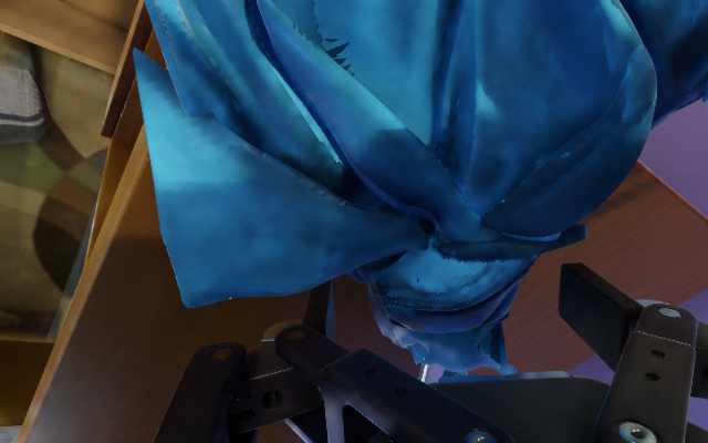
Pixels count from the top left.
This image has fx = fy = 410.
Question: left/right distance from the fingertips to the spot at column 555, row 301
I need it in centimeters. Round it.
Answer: Right by 10 cm.

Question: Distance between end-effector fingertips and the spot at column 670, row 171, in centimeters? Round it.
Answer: 34 cm.

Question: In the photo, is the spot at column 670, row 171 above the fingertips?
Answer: Yes.

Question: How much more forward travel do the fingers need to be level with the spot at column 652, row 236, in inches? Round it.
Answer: 3 in.

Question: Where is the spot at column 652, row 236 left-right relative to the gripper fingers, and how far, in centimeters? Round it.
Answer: Right by 14 cm.

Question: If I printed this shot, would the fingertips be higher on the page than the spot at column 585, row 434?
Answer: Yes.

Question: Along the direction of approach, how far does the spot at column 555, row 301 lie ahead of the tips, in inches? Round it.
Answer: 4 in.

